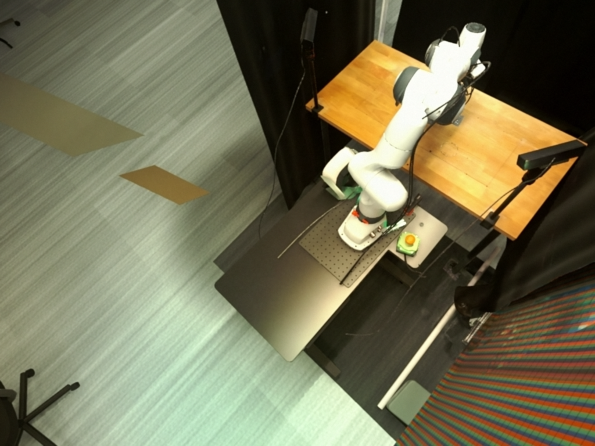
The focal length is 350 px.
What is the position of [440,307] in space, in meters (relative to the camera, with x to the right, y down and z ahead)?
(0.907, 0.535, 2.211)

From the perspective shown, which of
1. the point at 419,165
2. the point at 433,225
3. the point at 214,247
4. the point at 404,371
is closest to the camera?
the point at 433,225

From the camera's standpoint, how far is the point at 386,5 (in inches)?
85.37

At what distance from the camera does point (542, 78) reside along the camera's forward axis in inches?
69.97

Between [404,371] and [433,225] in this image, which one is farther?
[404,371]

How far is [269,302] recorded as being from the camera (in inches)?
59.71

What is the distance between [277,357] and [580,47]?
7.385 feet

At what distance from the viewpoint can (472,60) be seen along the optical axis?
4.135ft

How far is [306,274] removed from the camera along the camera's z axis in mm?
1543

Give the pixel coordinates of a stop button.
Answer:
(408, 241)

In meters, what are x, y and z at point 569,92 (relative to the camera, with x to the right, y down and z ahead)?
(1.364, -0.653, 1.749)

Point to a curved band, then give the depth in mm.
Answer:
(331, 169), 1485 mm

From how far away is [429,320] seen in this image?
2.191m

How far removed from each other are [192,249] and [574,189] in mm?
2301

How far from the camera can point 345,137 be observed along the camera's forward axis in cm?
266.5

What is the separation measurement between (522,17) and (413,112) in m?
1.228

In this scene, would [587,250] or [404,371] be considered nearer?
[587,250]

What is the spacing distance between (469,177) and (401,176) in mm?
1014

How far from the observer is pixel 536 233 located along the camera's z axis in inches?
69.61
